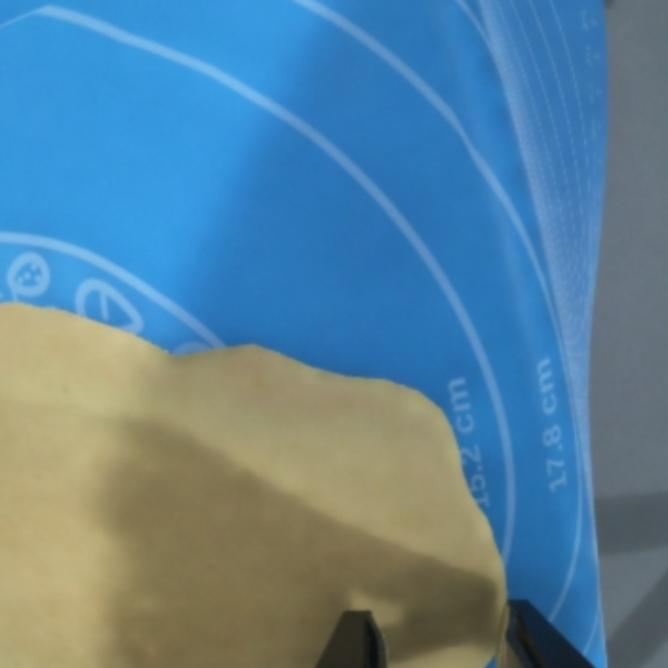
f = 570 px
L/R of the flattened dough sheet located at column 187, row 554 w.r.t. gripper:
left
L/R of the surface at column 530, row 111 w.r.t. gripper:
right
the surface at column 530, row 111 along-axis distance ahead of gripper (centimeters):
4.8
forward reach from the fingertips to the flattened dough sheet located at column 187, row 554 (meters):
0.006
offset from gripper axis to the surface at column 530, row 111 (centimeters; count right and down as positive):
1.9, -8.1
